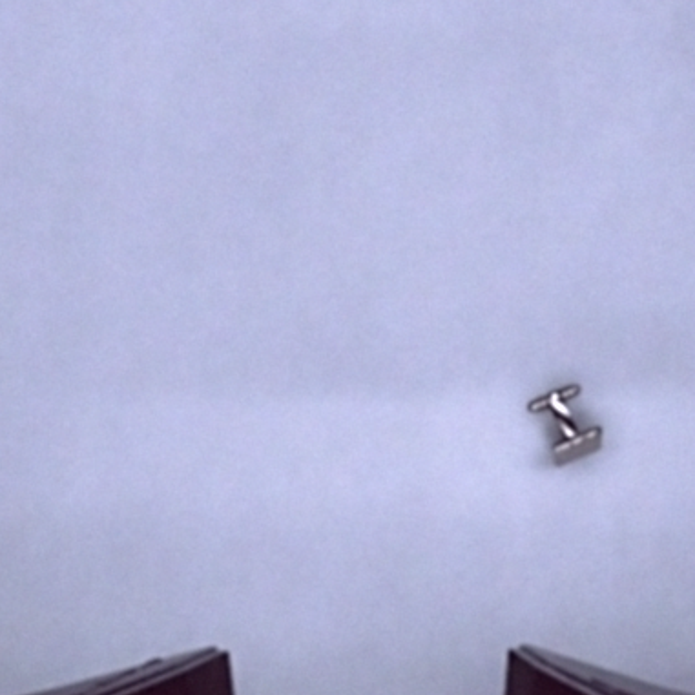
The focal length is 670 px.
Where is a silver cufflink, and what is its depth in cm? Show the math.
Pixel: (577, 447)
Edges: (551, 391), (583, 457)
Apparent span = √((583 − 551)² + (457 − 391)²) = 73 px
True span ≈ 2.2 cm
Depth = focal length × true span ÷ apparent span = 670 × 2.2 ÷ 73 = 20.2 cm
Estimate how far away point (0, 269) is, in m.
0.214
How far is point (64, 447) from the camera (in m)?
0.209
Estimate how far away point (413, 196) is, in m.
0.215
